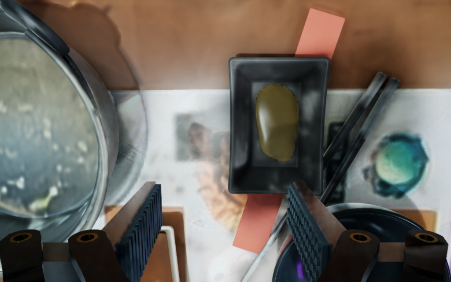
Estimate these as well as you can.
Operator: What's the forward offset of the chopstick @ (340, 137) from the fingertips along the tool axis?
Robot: approximately 81 mm
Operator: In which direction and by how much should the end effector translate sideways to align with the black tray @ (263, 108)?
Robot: right 28 mm
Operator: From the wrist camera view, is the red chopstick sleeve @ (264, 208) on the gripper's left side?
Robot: no
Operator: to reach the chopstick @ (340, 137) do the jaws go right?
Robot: yes
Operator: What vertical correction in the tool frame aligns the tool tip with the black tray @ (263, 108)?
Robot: up 39 mm
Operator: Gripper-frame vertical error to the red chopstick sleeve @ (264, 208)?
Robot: down 42 mm
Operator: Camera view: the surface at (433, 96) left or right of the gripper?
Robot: right
